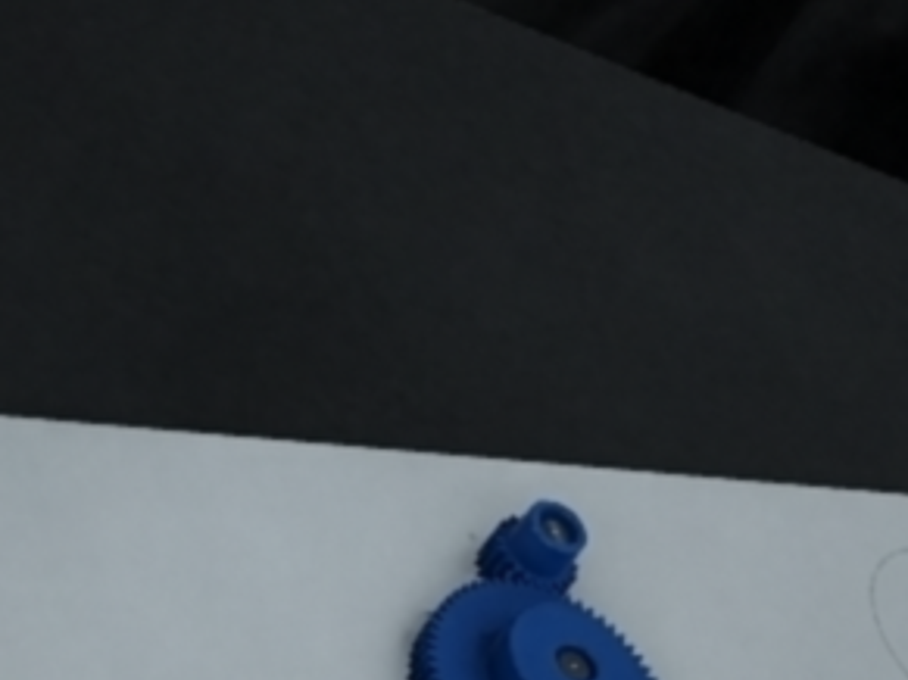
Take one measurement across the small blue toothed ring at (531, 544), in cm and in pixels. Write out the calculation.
True span ≈ 1.9 cm
Endpoints: (524, 581), (542, 499)
Span in pixels = √((542 − 524)² + (581 − 499)²) = 84 px
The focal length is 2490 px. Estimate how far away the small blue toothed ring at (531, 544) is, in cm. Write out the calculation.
Depth = focal length × true span / span in pixels = 2490 × 1.9 / 84 = 56.3 cm
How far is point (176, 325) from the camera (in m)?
0.60
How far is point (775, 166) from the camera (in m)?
0.79
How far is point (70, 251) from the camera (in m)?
0.60
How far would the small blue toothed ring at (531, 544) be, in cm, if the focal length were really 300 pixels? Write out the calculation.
Depth = focal length × true span / span in pixels = 300 × 1.9 / 84 = 6.8 cm
